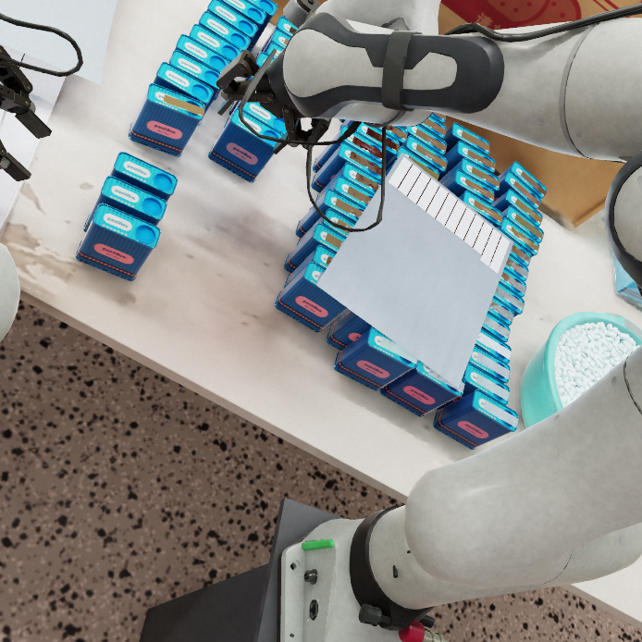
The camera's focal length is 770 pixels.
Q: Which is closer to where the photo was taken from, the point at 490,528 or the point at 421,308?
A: The point at 490,528 is the nearer one.
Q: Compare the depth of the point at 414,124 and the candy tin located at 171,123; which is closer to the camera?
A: It looks like the point at 414,124 is nearer.
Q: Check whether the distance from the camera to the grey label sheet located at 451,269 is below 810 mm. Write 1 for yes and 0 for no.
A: 0
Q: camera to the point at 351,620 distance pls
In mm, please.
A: 850 mm from the camera.
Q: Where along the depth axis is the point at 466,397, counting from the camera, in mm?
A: Close to 1121 mm.
